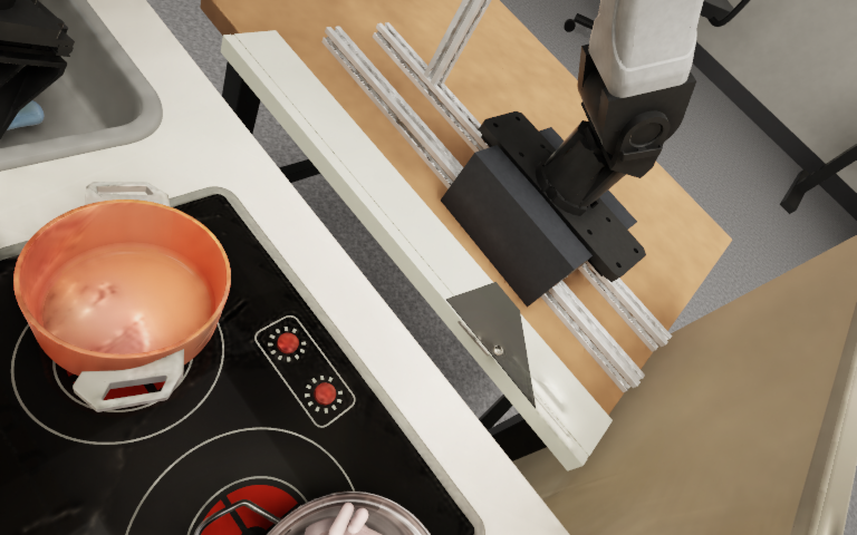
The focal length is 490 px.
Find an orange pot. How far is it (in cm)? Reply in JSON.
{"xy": [97, 266], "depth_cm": 25.3}
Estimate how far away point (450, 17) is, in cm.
74.1
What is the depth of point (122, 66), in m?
0.331
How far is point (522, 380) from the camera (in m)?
0.403
